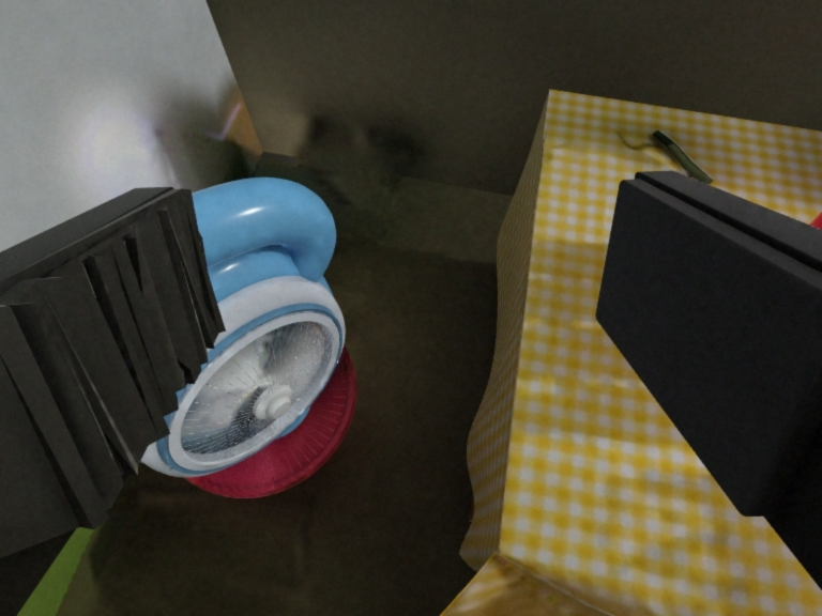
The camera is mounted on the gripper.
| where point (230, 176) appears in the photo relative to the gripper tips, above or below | above |
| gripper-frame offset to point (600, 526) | right: 6.0 inches, down: 11.5 inches, forward: 6.3 inches |
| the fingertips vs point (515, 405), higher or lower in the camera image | higher |
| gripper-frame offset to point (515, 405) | right: 3.8 inches, down: 9.3 inches, forward: 9.4 inches |
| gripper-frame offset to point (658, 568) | right: 7.5 inches, down: 12.1 inches, forward: 5.3 inches |
